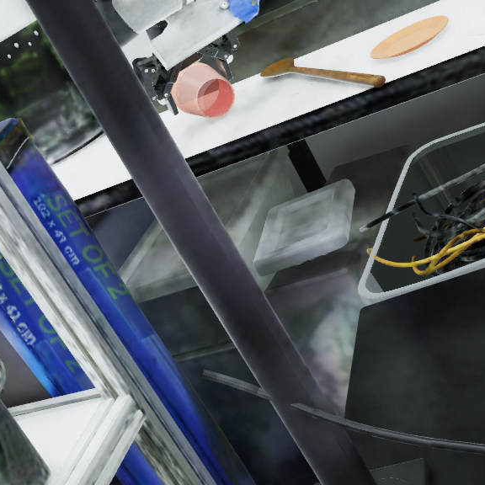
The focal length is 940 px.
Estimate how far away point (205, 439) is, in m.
1.362
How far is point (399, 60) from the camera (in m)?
1.117
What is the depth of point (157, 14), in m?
1.063
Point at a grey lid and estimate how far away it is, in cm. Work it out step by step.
Location: (300, 242)
Edge pixels: (257, 247), (352, 209)
Apparent span = √((352 - 257)² + (247 - 209)²) = 102 px
Physical span ≈ 15.1 cm
Distance = focal length · physical span / apparent span = 940 · 15.1 / 102 = 139.2 cm
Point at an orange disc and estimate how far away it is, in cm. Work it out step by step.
Location: (428, 29)
Edge pixels: (371, 57), (448, 19)
Apparent span = √((448 - 371)² + (57 - 19)²) = 86 px
Physical span ≈ 10.0 cm
Distance = focal length · physical span / apparent span = 940 · 10.0 / 86 = 109.3 cm
